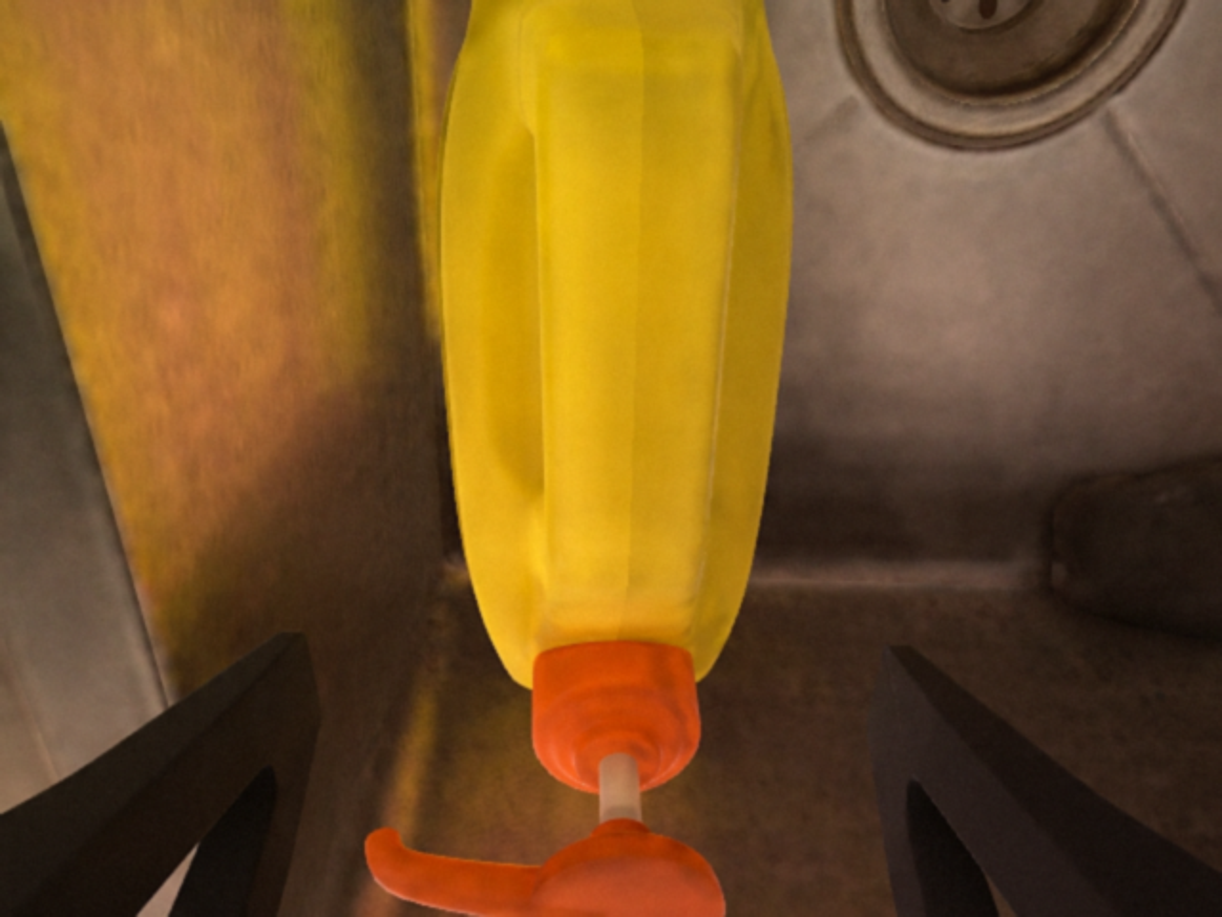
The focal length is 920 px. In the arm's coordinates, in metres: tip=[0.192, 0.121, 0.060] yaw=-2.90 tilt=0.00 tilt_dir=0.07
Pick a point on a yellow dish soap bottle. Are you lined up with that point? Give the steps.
Yellow dish soap bottle: at (625, 203)
Going straight down, the gripper lands at: (599, 552)
Gap right in the picture ≈ 0.003 m
Gap up in the picture ≈ 0.049 m
Picture right, in the arm's axes = (cos(yaw), sin(yaw)) = (cos(-2.90), sin(-2.90)) = (-0.971, -0.239)
Picture up, in the arm's axes = (-sin(yaw), cos(yaw)) = (0.239, -0.971)
Move = gap right * picture right + gap up * picture up = 0.003 * (-0.971, -0.239) + 0.049 * (0.239, -0.971) = (0.009, -0.048) m
New position = tip + move = (0.192, 0.121) + (0.009, -0.048) = (0.201, 0.073) m
Length of the move = sqrt(0.009^2 + (-0.048)^2) = 0.049 m
Lined up (within 0.02 m)? 0.049 >= 0.02, so no
